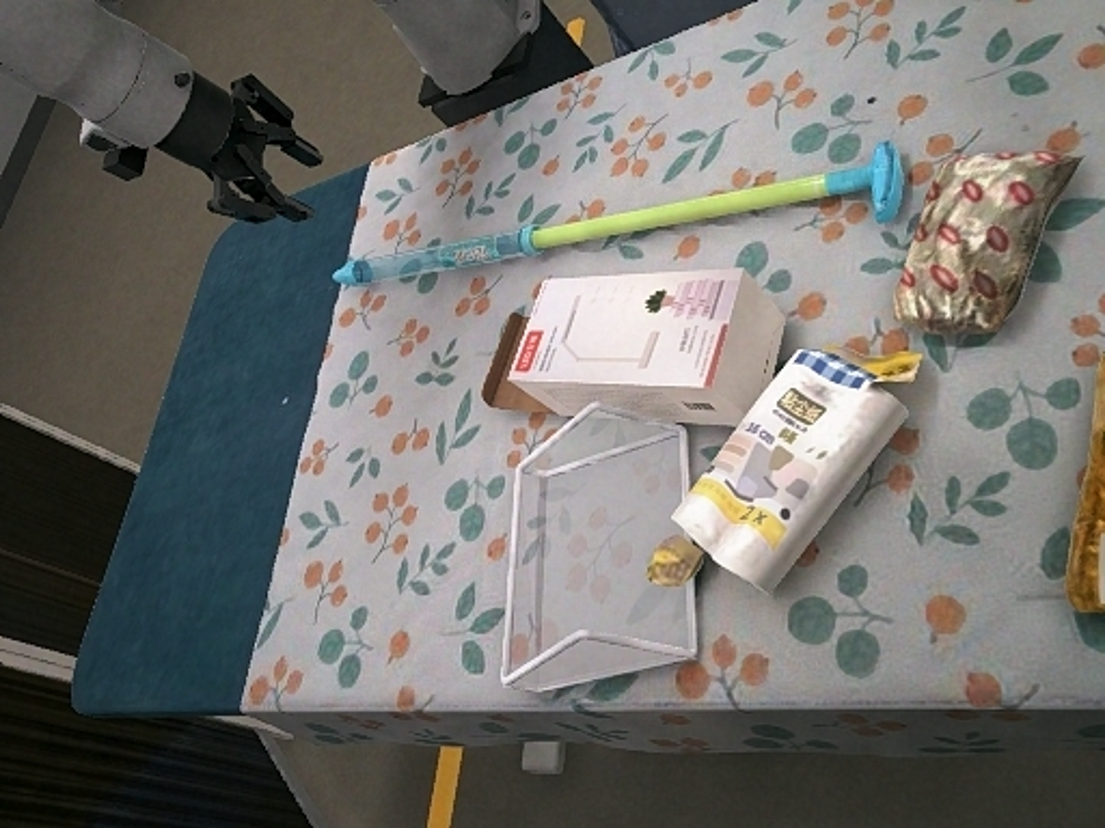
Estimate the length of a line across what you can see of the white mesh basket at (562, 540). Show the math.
Physical span: about 21.4 cm
Edges: (598, 401), (598, 679)
Apparent span = 679 - 401 = 278 px
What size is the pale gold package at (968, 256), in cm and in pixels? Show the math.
Physical span: about 15.2 cm
Edges: (934, 334), (1015, 151)
Apparent span = sqrt((1015 - 934)^2 + (334 - 151)^2) = 200 px
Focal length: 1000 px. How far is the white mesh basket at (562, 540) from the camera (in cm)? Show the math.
Depth = focal length * physical span / apparent span = 1000 * 21.4 / 278 = 77.0 cm
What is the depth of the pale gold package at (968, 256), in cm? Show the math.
Depth = focal length * physical span / apparent span = 1000 * 15.2 / 200 = 76.0 cm
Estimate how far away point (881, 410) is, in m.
0.69
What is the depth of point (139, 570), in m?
1.21
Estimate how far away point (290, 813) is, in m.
1.71
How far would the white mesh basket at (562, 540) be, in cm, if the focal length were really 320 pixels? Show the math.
Depth = focal length * physical span / apparent span = 320 * 21.4 / 278 = 24.6 cm
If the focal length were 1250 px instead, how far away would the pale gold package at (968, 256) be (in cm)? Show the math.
Depth = focal length * physical span / apparent span = 1250 * 15.2 / 200 = 95.0 cm
